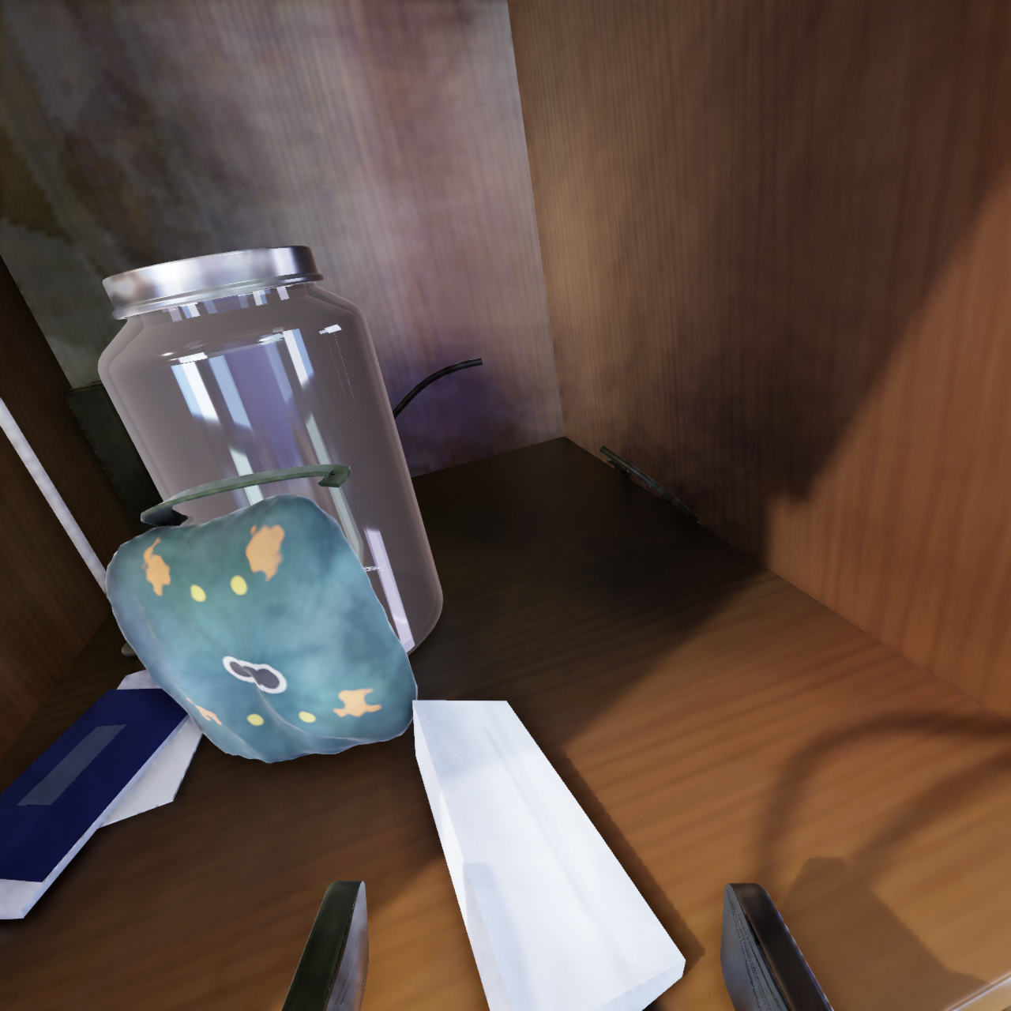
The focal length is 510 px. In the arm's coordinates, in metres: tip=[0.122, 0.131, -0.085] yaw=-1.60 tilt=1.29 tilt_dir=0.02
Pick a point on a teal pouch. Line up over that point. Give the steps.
Teal pouch: at (256, 634)
Where the gripper would land: (547, 913)
Offset right in the image: about -0.075 m
Offset up in the image: about 0.055 m
Image right, in the arm's axes = (cos(yaw), sin(yaw)) = (cos(-1.60), sin(-1.60)) = (-0.029, -1.000)
Image up, in the arm's axes = (-sin(yaw), cos(yaw)) = (1.000, -0.029)
Move = offset right * image right + offset up * image up = -0.075 * (-0.029, -1.000) + 0.055 * (1.000, -0.029) = (0.057, 0.073) m
Target = tip + move = (0.122, 0.131) + (0.057, 0.073) = (0.179, 0.204) m
Length of the move = sqrt(0.057^2 + 0.073^2) = 0.093 m
Lined up before moving (within 0.02 m)? 0.093 >= 0.02, so no
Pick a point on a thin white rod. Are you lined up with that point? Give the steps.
Thin white rod: at (5, 419)
Where the gripper would land: (547, 913)
Offset right in the image: about -0.208 m
Offset up in the image: about 0.150 m
Image right, in the arm's axes = (cos(yaw), sin(yaw)) = (cos(-1.60), sin(-1.60)) = (-0.029, -1.000)
Image up, in the arm's axes = (-sin(yaw), cos(yaw)) = (1.000, -0.029)
Move = offset right * image right + offset up * image up = -0.208 * (-0.029, -1.000) + 0.150 * (1.000, -0.029) = (0.156, 0.204) m
Target = tip + move = (0.122, 0.131) + (0.156, 0.204) = (0.278, 0.335) m
Length of the move = sqrt(0.156^2 + 0.204^2) = 0.257 m
Lined up (within 0.02 m)? 0.257 >= 0.02, so no
